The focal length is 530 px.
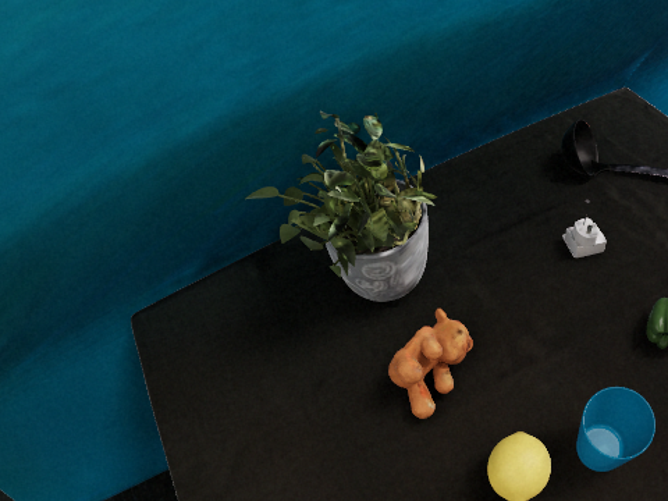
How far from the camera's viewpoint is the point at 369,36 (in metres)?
0.580

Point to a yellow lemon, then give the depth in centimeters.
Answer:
(505,469), 46.4 centimeters

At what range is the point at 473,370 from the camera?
0.604 m

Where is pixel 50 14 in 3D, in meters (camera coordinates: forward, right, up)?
(0.412, -0.261, 0.221)

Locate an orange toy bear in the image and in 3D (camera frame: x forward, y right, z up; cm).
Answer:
(420, 354), at (58.1, 9.7, -11.6)

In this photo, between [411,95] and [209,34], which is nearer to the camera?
[209,34]

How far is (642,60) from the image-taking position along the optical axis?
2.874ft

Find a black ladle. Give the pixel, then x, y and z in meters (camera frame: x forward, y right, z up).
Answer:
(579, 145), at (0.780, 0.390, 0.176)

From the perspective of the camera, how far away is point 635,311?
0.601 m

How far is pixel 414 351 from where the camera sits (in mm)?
578

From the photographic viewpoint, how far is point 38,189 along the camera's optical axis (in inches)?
20.65

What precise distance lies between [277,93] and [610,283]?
482 mm

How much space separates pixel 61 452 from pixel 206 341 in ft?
1.508

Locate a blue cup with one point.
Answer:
(618,437)

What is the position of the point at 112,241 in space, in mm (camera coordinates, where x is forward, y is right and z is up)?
(648, -287, 16)

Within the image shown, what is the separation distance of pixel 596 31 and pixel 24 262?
0.894 meters

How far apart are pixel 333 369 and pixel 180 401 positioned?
21.1 centimetres

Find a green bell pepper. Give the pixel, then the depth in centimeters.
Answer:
(665, 316), 53.6 centimeters

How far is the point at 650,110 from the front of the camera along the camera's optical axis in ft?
2.727

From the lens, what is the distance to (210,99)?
1.816 feet

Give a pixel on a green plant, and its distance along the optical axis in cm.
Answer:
(393, 262), 59.9 cm

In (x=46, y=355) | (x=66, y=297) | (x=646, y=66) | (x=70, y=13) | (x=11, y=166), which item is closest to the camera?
(x=70, y=13)

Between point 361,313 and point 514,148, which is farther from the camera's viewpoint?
point 514,148
